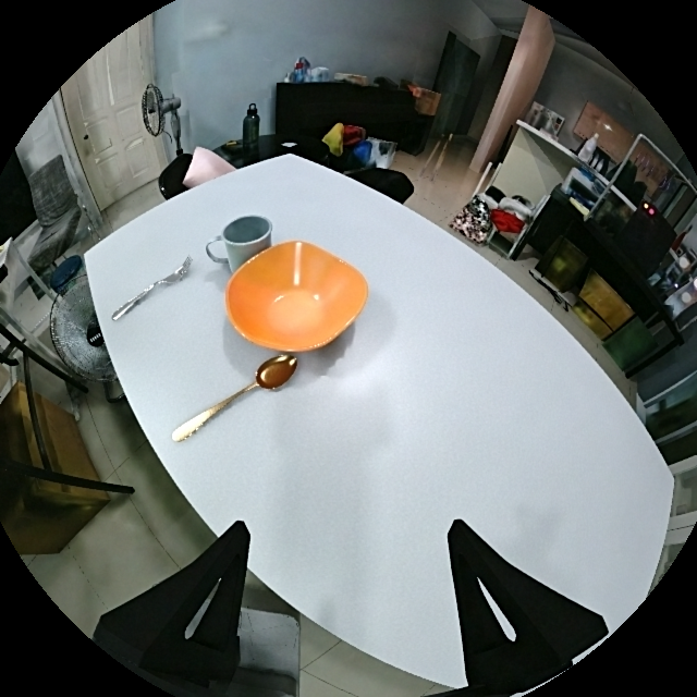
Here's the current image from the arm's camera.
In the eye-in-hand camera, the up/down gap between the gripper's aim and the grey mug at pixel (x=245, y=244) is 128 millimetres up.
Projected onto the approach axis, the distance from the fingertips to the gold spoon at pixel (x=282, y=369) comes to 272 millimetres.
Projected onto the approach axis, the distance from the fingertips to the grey mug at pixel (x=245, y=244) comes to 340 millimetres.
